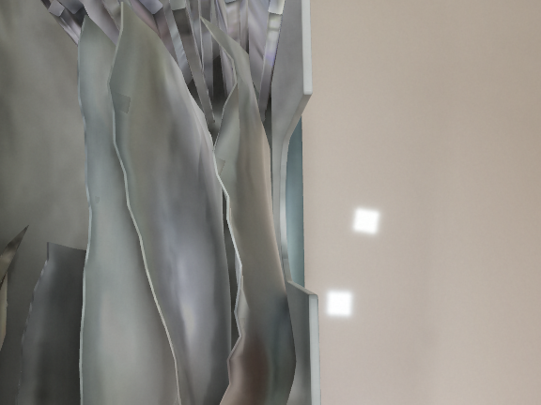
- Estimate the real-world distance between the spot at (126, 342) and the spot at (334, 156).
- ~5.5 in.
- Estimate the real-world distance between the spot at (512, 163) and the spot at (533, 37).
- ~2.2 in.
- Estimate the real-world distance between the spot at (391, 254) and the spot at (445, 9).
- ~4.1 in.
